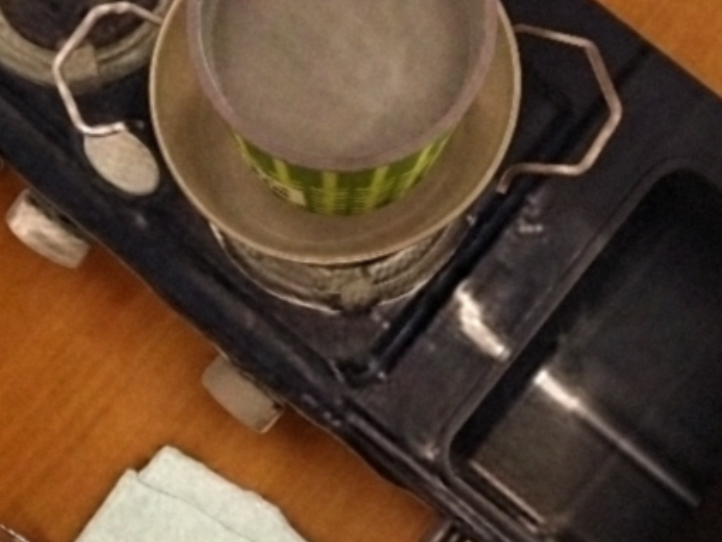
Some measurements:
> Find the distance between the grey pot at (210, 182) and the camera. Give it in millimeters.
Estimated at 169 millimeters.
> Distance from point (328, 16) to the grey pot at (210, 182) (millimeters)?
About 62 millimeters, straight-line.
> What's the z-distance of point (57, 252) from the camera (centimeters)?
I'd say 18.6 centimeters.
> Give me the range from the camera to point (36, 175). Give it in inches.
Roughly 6.9 inches.
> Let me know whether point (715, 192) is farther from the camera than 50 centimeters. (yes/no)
no
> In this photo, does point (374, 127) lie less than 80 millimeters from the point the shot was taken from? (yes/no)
no
